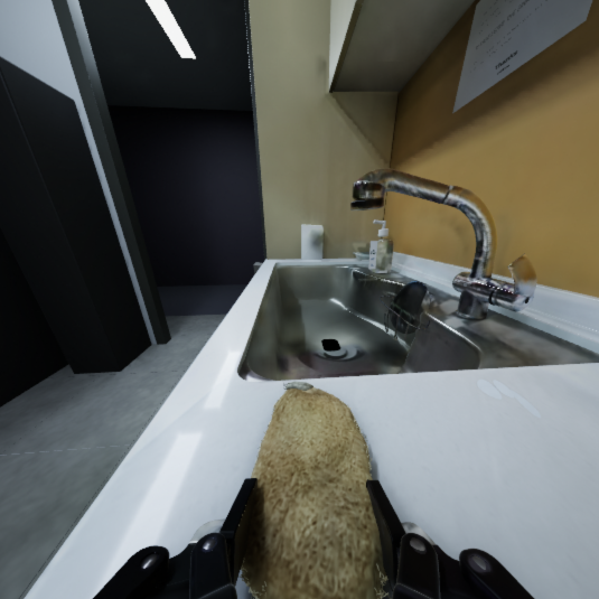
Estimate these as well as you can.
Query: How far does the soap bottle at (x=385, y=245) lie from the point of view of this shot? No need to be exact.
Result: 0.81 metres
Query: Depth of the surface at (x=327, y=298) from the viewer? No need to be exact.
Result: 1.07 metres
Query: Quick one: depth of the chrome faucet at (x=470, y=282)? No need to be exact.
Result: 0.40 metres
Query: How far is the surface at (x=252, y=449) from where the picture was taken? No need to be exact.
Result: 0.15 metres
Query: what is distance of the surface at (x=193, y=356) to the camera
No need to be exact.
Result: 1.79 metres
